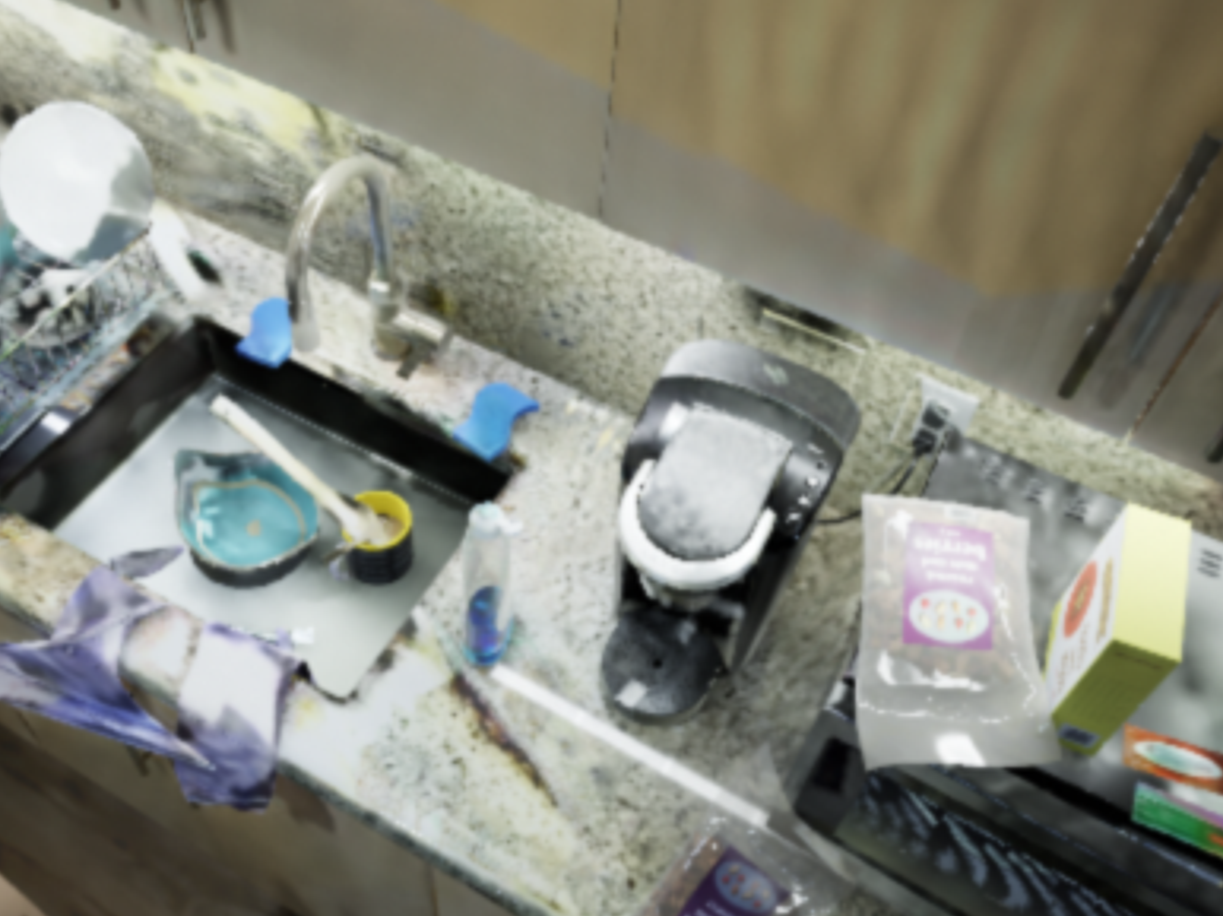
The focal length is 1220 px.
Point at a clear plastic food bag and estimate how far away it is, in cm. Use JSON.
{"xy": [958, 600], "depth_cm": 100.8}
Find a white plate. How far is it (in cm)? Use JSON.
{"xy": [90, 179], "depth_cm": 154.4}
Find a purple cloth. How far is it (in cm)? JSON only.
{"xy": [248, 692], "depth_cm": 129.0}
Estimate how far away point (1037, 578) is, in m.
1.086
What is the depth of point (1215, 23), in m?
0.605
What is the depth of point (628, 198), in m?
0.888
